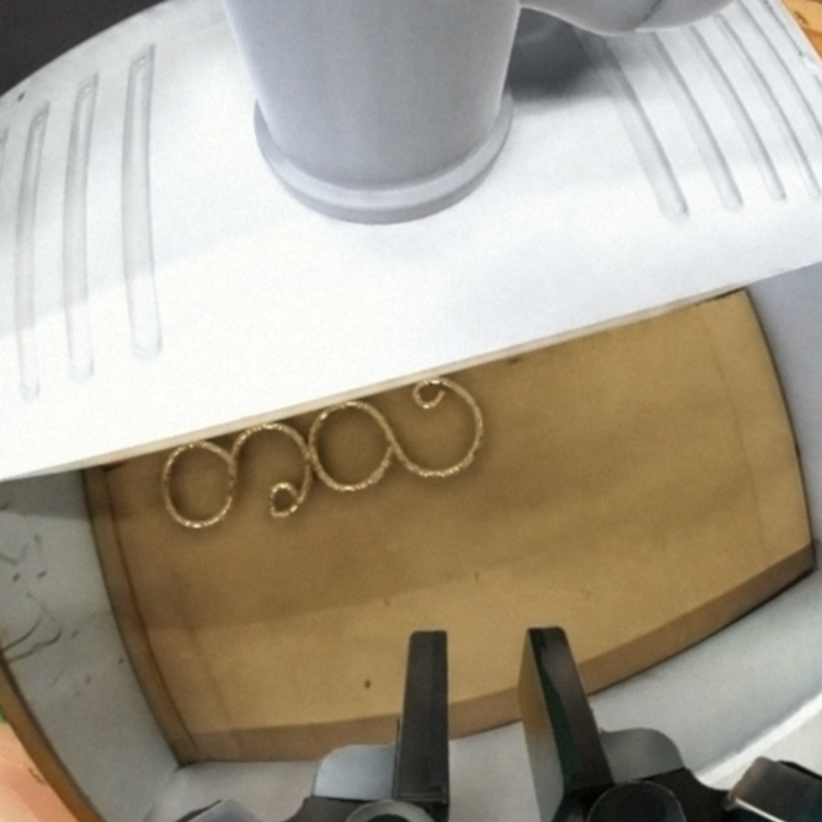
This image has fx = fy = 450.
the gold hook at (416, 393) offset from fingertips ... 1.8 centimeters to the left, then 3.2 centimeters up, then 10.3 centimeters forward
nearest fingertip candidate the spot at pixel (652, 178) vs the curly gold wire at (208, 523) ... The spot at pixel (652, 178)
sideways and up-down TCP shift to the spot at pixel (419, 294) ... 1.2 centimeters to the left, then 7.2 centimeters up
in-plane offset from the gripper's centerline to the spot at pixel (514, 717) ... 2.2 centimeters to the right, then 9.7 centimeters down
fingers to the spot at pixel (514, 717) forward along the gripper's pointing direction ... 5.1 centimeters
